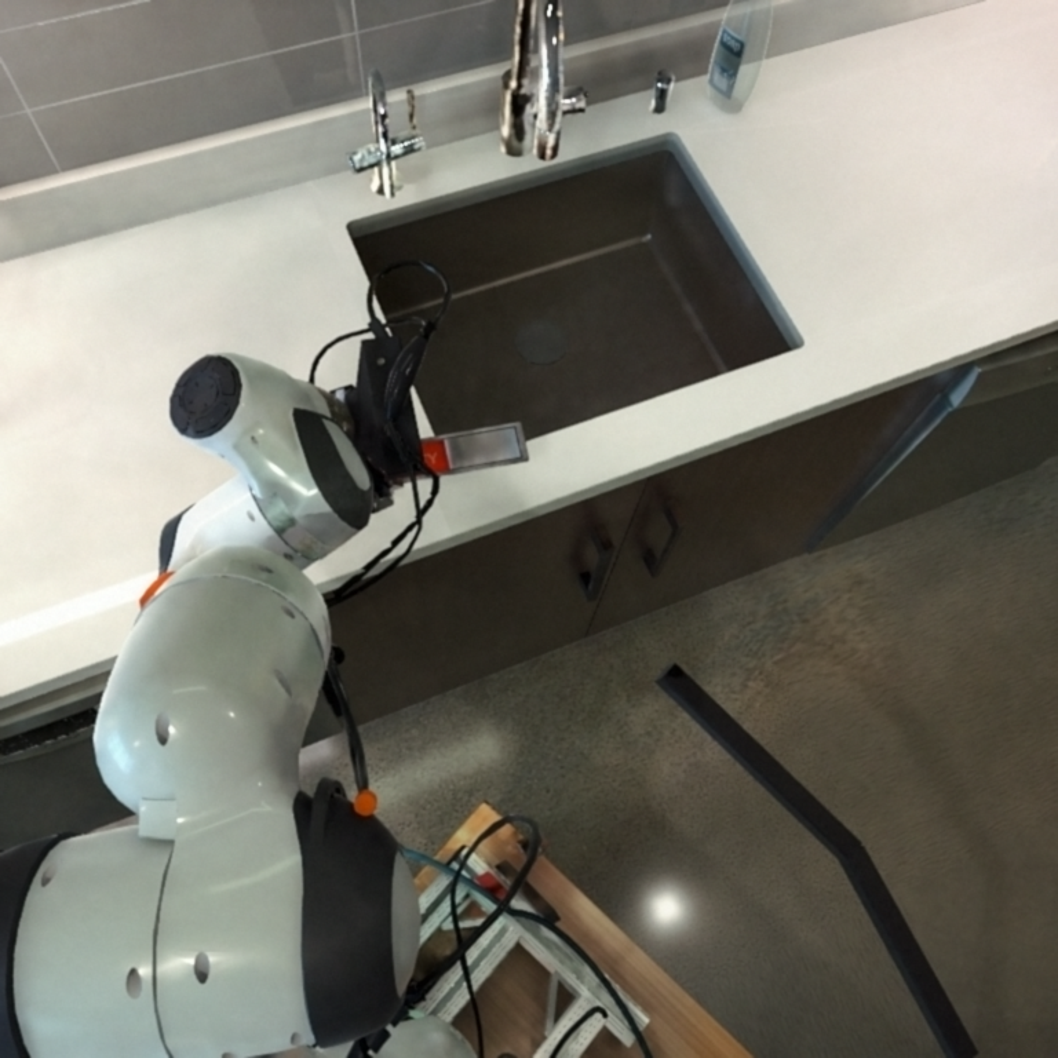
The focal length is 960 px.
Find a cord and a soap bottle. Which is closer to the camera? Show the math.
Cord: at (558, 930), depth ≈ 106.1 cm
Soap bottle: at (745, 40), depth ≈ 135.0 cm
Depths: 106.1 < 135.0
Closer to the camera: cord
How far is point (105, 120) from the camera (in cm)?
118.1
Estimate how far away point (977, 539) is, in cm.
217.2
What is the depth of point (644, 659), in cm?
201.4
